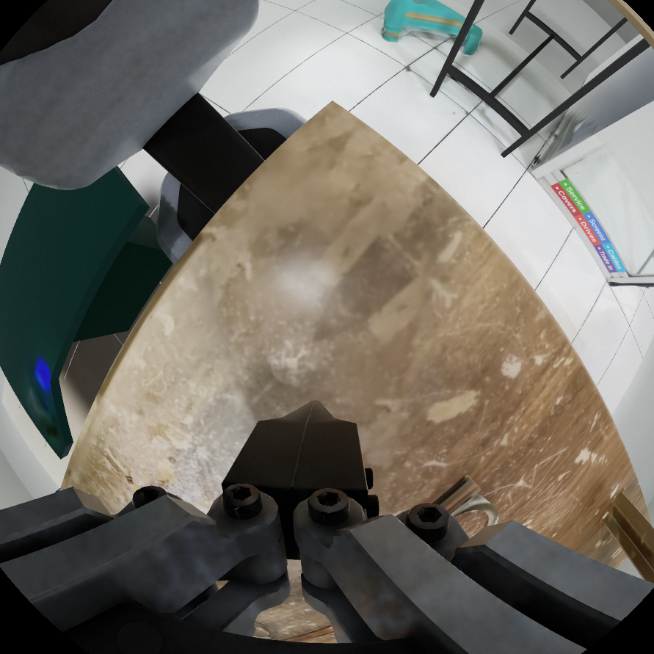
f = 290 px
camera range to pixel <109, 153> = 4.7 inches
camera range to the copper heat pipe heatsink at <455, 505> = 5.0 inches
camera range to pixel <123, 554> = 0.6 inches
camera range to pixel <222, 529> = 1.2 inches
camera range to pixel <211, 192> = 16.8 inches
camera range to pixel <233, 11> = 3.3 inches
